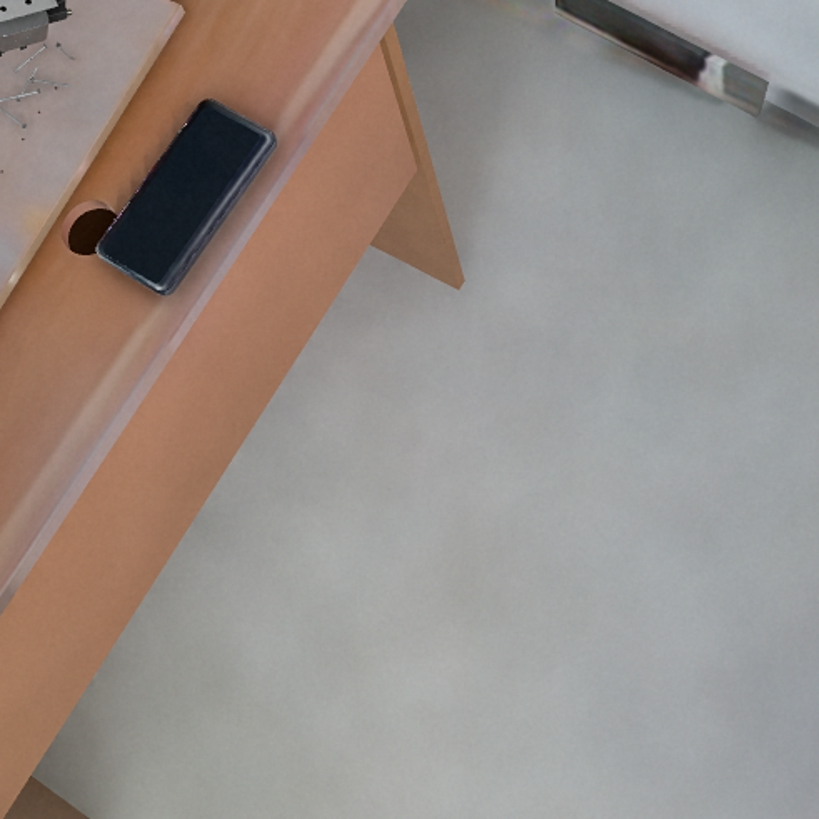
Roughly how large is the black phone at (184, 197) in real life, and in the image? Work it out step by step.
Actual size ≈ 16.4 cm
Endpoints: (129, 276), (243, 116)
Size in the image = √((243 − 129)² + (276 − 116)²) = 196 px
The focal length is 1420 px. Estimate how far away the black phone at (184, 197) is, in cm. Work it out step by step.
Distance from the camera = focal length × actual size / size in the image = 1420 × 16.4 / 196 = 118.8 cm
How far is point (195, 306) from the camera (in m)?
1.153
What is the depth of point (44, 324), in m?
1.174
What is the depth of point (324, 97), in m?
1.192
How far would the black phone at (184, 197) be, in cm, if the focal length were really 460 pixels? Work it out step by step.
Distance from the camera = focal length × actual size / size in the image = 460 × 16.4 / 196 = 38.5 cm
